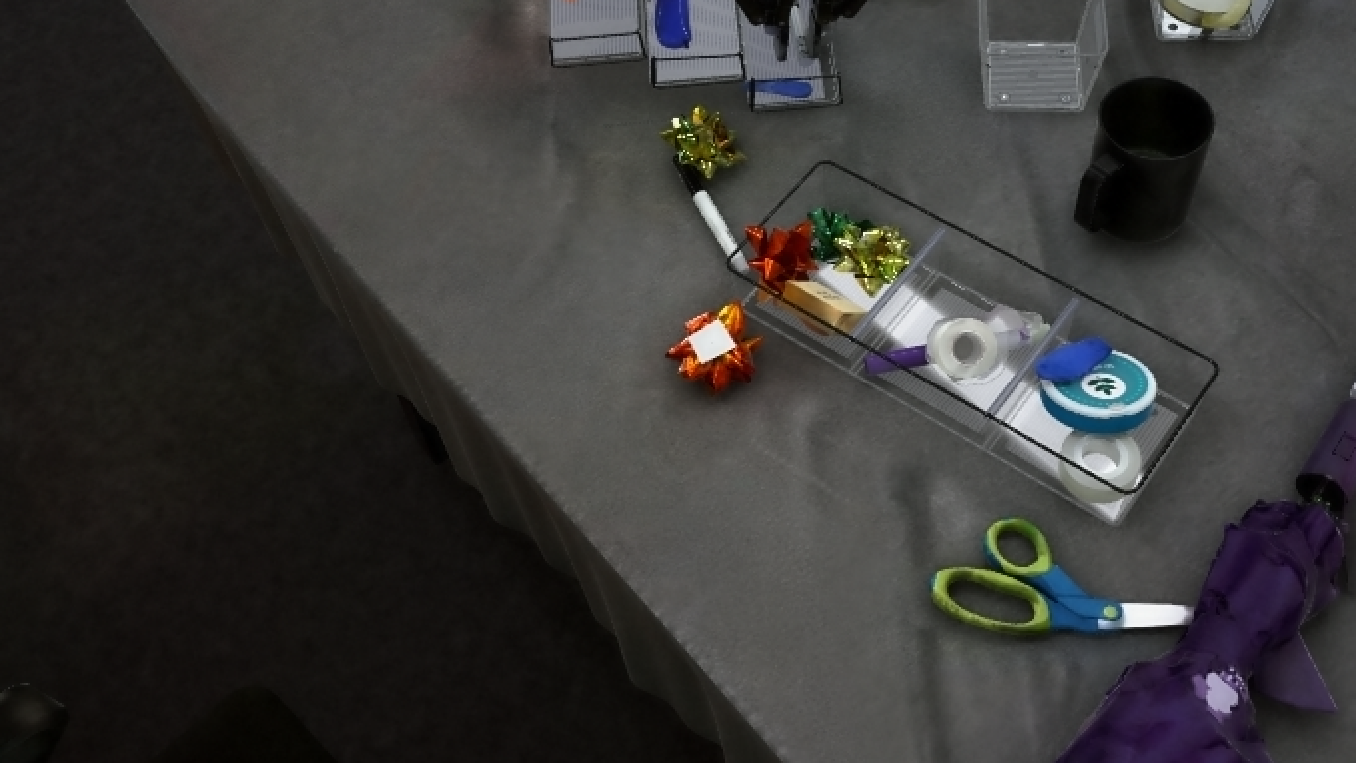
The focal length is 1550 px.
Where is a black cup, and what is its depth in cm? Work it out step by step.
Position in the image: (1171, 150)
Edges: (1126, 241), (1166, 78)
Span in the image = √((1166 - 1126)² + (241 - 78)²) = 168 px
Physical span ≈ 12.4 cm
Distance from the camera = focal length · physical span / span in the image = 1550 · 12.4 / 168 = 114.4 cm
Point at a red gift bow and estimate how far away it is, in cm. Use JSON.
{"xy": [777, 260], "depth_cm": 114.7}
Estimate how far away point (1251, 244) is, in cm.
117.7
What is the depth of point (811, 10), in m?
1.27
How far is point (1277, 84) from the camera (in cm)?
127.7
